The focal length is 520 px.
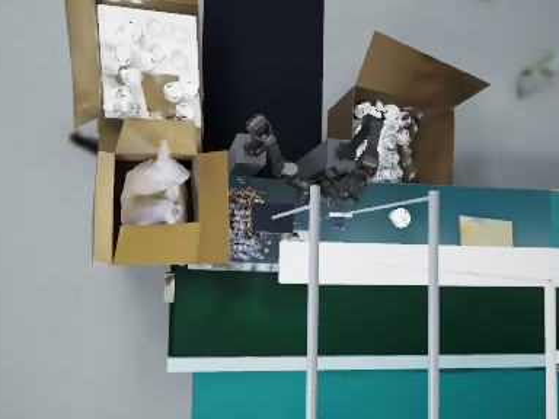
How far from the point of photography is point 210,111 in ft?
10.41

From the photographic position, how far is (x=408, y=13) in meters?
3.45

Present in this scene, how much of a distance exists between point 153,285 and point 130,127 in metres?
1.13

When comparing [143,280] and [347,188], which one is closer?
[347,188]

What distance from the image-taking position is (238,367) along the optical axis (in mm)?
2349

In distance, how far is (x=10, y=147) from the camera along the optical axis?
2958 mm

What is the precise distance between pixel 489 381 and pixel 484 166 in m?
1.48

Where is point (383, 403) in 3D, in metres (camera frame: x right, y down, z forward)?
(0.496, 0.927, 2.487)

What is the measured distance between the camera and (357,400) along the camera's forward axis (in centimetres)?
246.5

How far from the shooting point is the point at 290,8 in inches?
130.24

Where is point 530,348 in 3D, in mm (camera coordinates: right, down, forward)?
(1263, 699, 2639)

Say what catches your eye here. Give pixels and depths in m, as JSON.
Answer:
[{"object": "plastic bag", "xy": [163, 198], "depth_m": 2.244}]

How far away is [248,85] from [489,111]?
64.35 inches

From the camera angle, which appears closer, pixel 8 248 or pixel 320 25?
pixel 8 248

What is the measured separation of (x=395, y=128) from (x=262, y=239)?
3.601 ft

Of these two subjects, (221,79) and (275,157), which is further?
(221,79)

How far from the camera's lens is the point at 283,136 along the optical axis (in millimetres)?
3244

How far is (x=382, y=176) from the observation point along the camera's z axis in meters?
2.94
